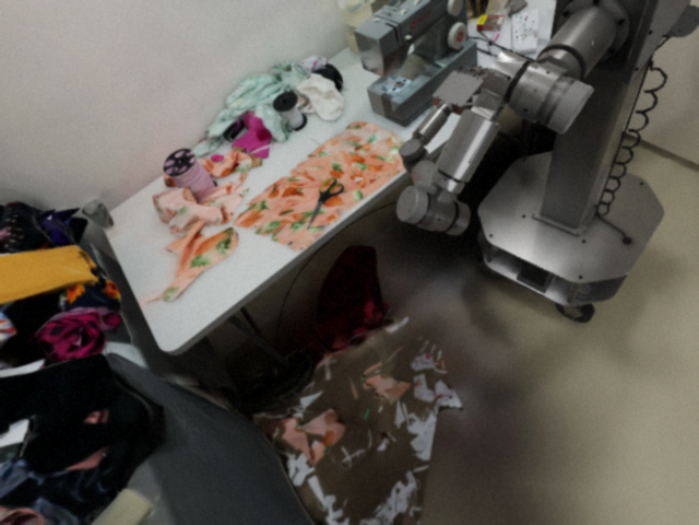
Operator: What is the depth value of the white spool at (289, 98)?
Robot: ~1.46 m
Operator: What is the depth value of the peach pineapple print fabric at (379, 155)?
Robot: ~1.35 m
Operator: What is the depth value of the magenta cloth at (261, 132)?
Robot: ~1.51 m
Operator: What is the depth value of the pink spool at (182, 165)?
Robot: ~1.35 m
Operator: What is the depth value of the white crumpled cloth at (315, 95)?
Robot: ~1.53 m
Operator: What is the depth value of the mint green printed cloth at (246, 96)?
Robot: ~1.54 m
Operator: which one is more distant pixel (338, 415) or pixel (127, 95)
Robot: pixel (338, 415)
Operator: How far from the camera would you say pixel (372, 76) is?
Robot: ~1.59 m
